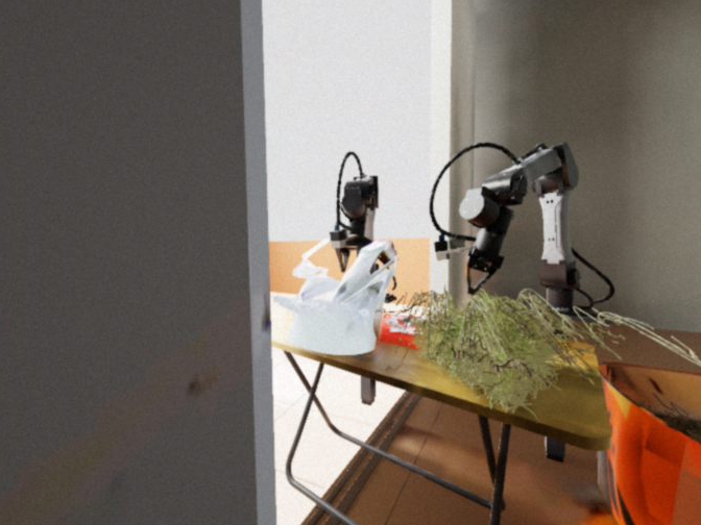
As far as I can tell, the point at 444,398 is 42.6 centimetres from the camera.
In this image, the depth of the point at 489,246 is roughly 65.2 centimetres.
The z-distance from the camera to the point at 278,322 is 83.5 centimetres.
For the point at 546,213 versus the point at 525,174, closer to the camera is the point at 525,174.
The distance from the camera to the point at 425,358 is 55.9 centimetres.
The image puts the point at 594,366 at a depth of 52.3 centimetres.
